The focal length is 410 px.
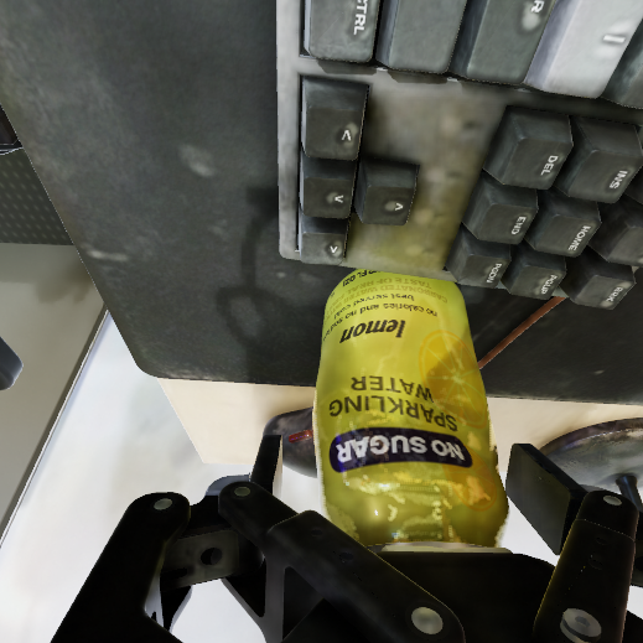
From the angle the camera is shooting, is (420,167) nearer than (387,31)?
No

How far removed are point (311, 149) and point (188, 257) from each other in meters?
0.09

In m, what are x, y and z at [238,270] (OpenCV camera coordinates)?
(-0.038, -0.022, 0.195)

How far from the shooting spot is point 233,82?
5.50 inches

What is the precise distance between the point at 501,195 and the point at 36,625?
766 millimetres

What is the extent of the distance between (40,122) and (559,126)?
6.47 inches

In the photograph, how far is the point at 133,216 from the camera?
0.18m

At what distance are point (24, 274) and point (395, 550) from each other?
121.6 cm

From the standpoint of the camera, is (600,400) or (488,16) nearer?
(488,16)

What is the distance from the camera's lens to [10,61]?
5.48 inches

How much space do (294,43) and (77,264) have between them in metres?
1.13

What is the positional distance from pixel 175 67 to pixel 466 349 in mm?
136

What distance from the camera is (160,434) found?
74.3 cm

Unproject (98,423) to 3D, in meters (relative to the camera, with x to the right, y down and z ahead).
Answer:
(-0.412, 0.195, 0.758)

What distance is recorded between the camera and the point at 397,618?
0.06 metres

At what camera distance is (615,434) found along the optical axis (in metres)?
0.28

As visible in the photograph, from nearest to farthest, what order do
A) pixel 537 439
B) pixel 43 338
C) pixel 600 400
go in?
1. pixel 600 400
2. pixel 537 439
3. pixel 43 338

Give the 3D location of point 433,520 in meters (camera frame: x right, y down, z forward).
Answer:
(0.031, 0.055, 0.105)

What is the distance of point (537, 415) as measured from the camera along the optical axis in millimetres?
285

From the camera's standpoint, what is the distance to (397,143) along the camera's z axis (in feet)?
0.42

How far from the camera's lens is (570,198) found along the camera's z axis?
5.11 inches

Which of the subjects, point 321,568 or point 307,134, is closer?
point 321,568

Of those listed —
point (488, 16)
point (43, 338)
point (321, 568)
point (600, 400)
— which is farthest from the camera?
point (43, 338)
